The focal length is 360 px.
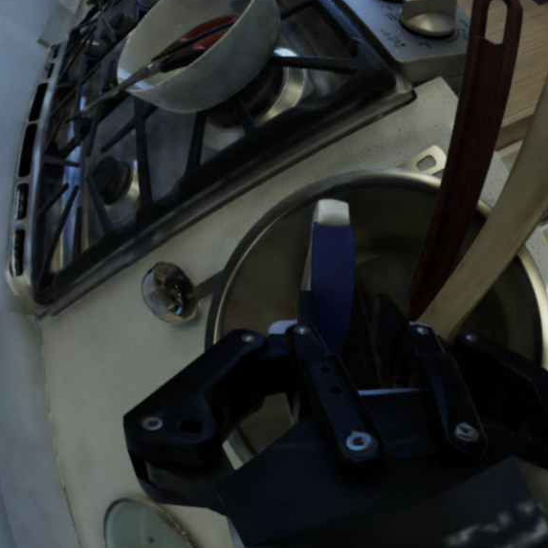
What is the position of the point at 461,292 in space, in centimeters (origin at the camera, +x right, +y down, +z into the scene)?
(8.3, 0.8, 14.6)

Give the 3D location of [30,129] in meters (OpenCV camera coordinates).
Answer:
(-0.479, -0.281, 0.559)

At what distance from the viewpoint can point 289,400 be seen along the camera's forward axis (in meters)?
0.121

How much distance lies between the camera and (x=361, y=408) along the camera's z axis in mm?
79

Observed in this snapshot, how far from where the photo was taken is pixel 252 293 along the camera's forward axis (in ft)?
0.705

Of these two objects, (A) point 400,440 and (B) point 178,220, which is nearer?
(A) point 400,440

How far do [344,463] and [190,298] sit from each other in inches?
11.58

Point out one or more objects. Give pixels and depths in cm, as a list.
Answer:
- cast iron stove grate (227, 163): 30.3 cm

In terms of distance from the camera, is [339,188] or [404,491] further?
[339,188]

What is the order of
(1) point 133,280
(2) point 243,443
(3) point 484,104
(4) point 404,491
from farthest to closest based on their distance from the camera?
1. (1) point 133,280
2. (2) point 243,443
3. (3) point 484,104
4. (4) point 404,491

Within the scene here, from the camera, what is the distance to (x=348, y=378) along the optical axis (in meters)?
0.090

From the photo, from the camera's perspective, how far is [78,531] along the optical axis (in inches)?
14.94

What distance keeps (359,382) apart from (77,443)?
1.364 ft

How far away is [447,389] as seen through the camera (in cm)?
8.4

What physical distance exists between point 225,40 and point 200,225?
7.13 inches

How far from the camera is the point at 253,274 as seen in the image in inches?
8.18

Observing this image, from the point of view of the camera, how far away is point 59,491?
1.300 ft

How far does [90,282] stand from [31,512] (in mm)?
340
